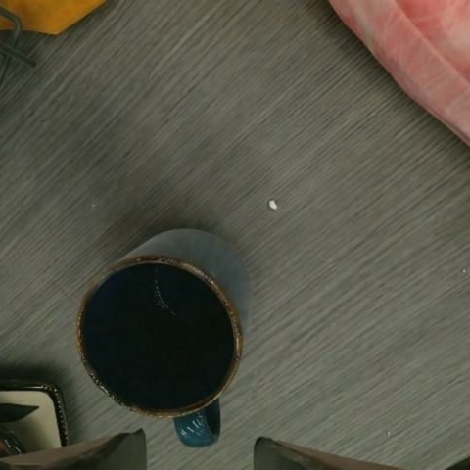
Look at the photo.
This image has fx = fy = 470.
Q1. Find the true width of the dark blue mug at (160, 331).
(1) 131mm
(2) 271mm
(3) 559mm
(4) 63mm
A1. (4)

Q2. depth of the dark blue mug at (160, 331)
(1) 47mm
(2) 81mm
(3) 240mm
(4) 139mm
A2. (3)

